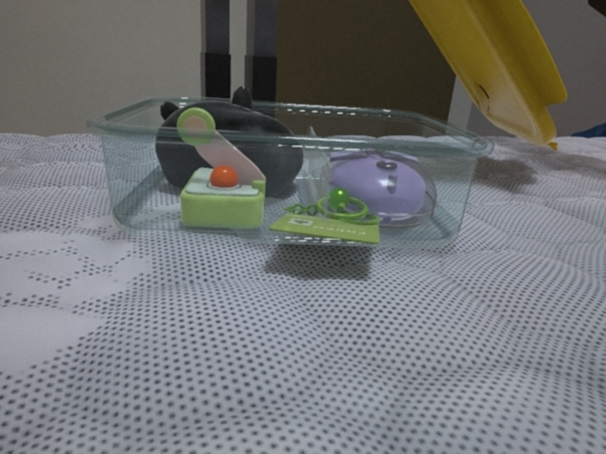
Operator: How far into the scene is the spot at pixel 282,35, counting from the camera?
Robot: around 155.3 centimeters
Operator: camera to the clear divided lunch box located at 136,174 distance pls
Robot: around 18.2 centimeters
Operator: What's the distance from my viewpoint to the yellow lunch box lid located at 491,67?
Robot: around 33.2 centimeters
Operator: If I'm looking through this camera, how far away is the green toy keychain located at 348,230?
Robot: around 18.2 centimeters
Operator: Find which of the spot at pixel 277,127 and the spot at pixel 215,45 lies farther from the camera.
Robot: the spot at pixel 215,45
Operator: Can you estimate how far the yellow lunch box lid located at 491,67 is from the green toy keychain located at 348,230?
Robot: around 23.3 centimeters
